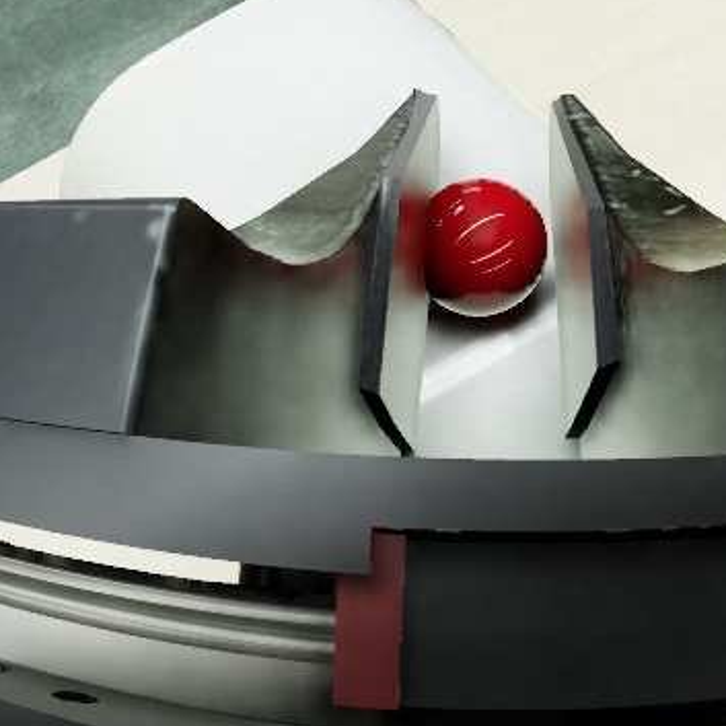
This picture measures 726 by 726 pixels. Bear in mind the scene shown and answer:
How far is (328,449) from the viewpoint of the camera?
0.07 meters

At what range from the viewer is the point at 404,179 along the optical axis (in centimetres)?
9.4

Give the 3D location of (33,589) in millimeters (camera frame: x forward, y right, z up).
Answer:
(39, -19, -13)

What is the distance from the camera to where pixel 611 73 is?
40.2 centimetres

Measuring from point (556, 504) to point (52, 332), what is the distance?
0.080 ft

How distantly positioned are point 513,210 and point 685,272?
7.3cm

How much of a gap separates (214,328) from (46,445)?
0.040 ft

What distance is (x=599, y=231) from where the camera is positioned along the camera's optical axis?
3.32 inches

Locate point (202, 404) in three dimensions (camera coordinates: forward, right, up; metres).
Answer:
(0.041, -0.009, -0.002)

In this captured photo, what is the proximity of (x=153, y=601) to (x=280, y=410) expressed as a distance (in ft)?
0.07

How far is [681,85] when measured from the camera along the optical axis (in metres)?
0.40

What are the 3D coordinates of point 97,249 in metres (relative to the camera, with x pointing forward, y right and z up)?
(0.035, -0.013, 0.005)

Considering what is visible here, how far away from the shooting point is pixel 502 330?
13.9 cm

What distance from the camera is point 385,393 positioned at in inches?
3.59

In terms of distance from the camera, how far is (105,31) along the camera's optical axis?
1.28m

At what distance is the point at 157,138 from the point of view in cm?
15.8
